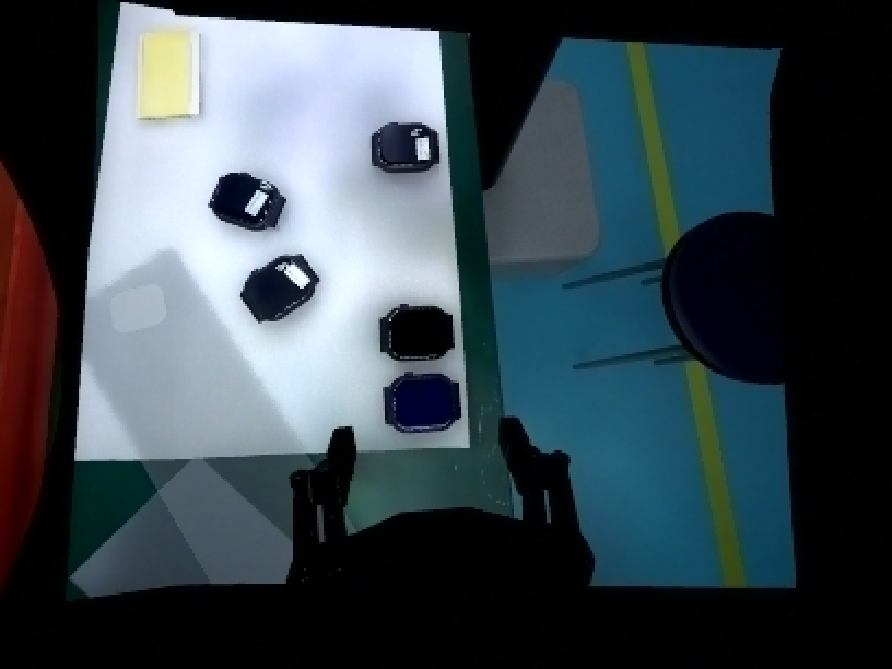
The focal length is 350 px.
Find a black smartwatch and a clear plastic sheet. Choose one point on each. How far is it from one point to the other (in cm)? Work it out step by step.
Black smartwatch: at (296, 283), depth ≈ 26.5 cm
Clear plastic sheet: at (197, 381), depth ≈ 26.4 cm
Difference in the image plane ≈ 10.5 cm
Depth difference = 26.5 − 26.4 = 0.1 cm
Distance = √(difference in the image plane² + depth difference²) = √(10.5² + 0.1²) = 10.5 cm
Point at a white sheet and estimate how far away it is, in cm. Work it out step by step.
Location: (307, 90)
Opposite edges: (94, 216), (456, 249)
Apparent span = √((456 − 94)² + (249 − 216)²) = 364 px
True span ≈ 29.9 cm
Distance = focal length × true span / apparent span = 350 × 29.9 / 364 = 28.8 cm
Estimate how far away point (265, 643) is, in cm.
1.7
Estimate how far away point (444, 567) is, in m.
0.102
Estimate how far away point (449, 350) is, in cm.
27.2
